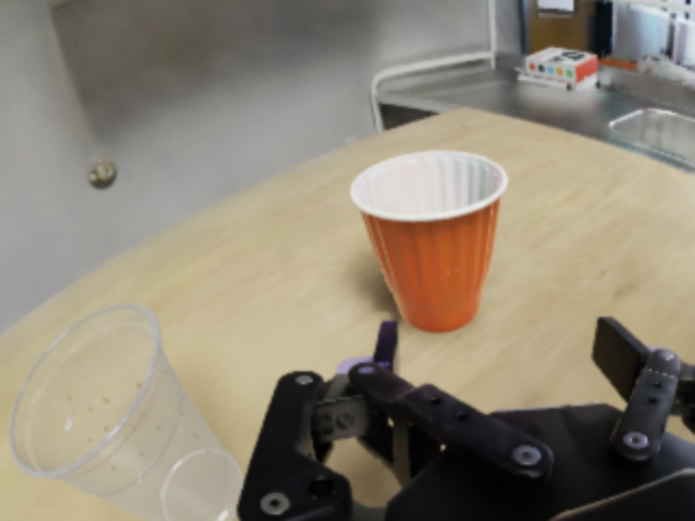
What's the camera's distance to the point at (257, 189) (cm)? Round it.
about 59 centimeters
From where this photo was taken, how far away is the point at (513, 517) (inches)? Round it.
about 2 inches
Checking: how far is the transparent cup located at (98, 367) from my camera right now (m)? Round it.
about 0.19 meters
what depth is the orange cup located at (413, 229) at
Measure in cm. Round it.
about 21 centimeters
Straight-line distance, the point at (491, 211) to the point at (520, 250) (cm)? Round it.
about 14 centimeters
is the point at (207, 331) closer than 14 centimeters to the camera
no
